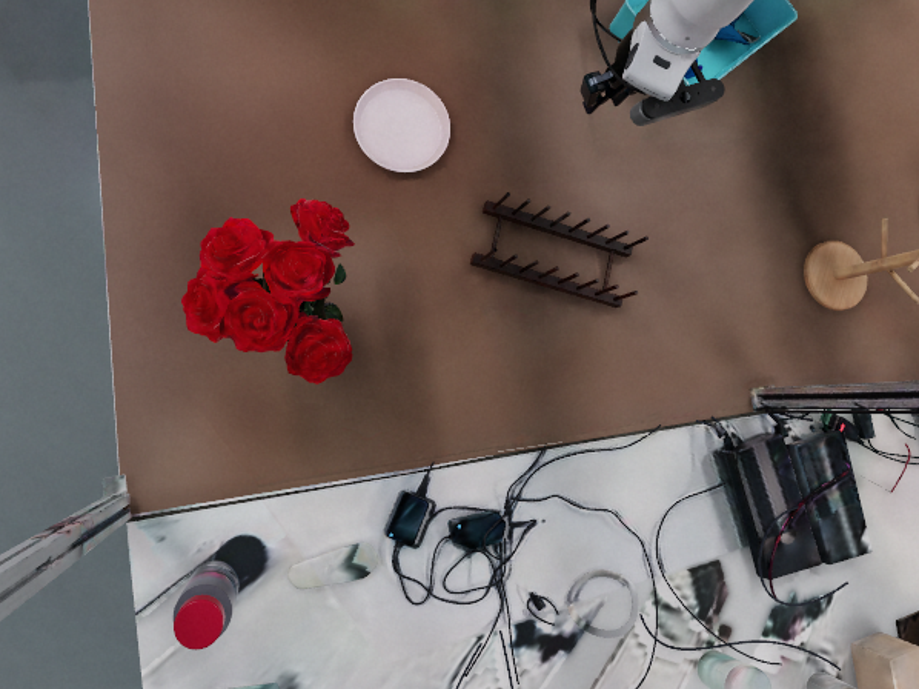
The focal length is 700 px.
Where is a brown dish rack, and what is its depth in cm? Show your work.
Position in the image: (509, 213)
Opposite edges: (549, 287), (567, 226)
Size in the image = √((567 - 549)² + (287 - 226)²) = 64 px
True size ≈ 12.6 cm
Depth = focal length · true size / size in the image = 700 · 12.6 / 64 = 137.8 cm
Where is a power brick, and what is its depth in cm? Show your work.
Position in the image: (412, 505)
Opposite edges: (397, 541), (415, 495)
Size in the image = √((415 - 397)² + (541 - 495)²) = 49 px
True size ≈ 8.1 cm
Depth = focal length · true size / size in the image = 700 · 8.1 / 49 = 115.7 cm
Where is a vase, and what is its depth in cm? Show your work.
Position in the image: (263, 325)
Opposite edges: (187, 288), (330, 291)
Size in the image = √((330 - 187)² + (291 - 288)²) = 143 px
True size ≈ 18.5 cm
Depth = focal length · true size / size in the image = 700 · 18.5 / 143 = 90.6 cm
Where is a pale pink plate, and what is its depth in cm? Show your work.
Position in the image: (414, 116)
Opposite edges: (353, 125), (449, 125)
Size in the image = 449 - 353 = 96 px
True size ≈ 18.2 cm
Depth = focal length · true size / size in the image = 700 · 18.2 / 96 = 132.7 cm
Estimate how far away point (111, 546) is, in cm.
176.9
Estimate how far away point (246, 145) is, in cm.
126.3
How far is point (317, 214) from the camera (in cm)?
95.7
